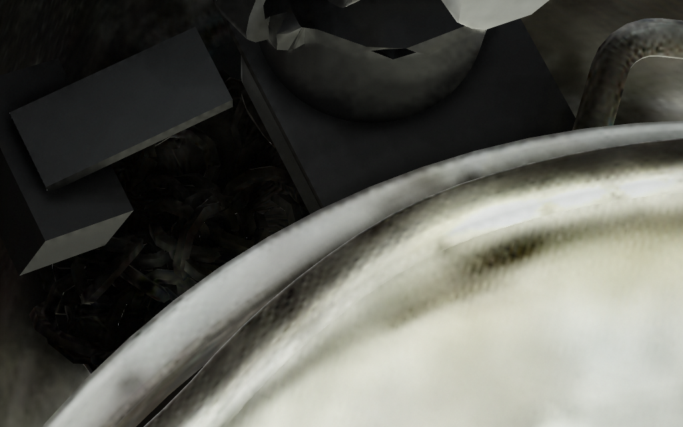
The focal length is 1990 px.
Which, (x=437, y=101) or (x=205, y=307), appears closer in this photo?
(x=205, y=307)

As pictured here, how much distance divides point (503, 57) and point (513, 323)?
0.086 meters

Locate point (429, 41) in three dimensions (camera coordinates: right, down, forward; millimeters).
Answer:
(18, -36, 419)

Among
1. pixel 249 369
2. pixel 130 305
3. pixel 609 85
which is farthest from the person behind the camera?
pixel 130 305

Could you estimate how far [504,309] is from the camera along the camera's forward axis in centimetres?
42.8

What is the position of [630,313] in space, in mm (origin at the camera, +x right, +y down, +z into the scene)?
(62, 21, 429)

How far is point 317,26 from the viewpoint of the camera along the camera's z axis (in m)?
0.417

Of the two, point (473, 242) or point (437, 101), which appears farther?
point (437, 101)

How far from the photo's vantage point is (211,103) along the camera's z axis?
1.529 ft

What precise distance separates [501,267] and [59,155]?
0.107 meters

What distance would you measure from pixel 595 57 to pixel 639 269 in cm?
6.1

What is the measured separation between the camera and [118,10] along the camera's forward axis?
620 millimetres

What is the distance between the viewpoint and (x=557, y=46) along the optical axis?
621 millimetres

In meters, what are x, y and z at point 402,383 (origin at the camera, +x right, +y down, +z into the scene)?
(0.013, 0.036, 0.422)

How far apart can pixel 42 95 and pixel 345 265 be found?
9.5 cm

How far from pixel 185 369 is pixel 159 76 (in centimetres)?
7.5

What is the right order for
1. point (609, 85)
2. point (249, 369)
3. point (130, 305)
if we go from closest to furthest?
point (249, 369) < point (609, 85) < point (130, 305)

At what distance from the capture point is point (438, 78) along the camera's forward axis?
460 millimetres

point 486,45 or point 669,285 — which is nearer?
point 669,285

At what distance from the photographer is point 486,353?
0.425m

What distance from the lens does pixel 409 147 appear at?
1.576ft

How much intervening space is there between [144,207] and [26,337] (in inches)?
2.11

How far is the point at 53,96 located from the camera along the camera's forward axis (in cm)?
46.5
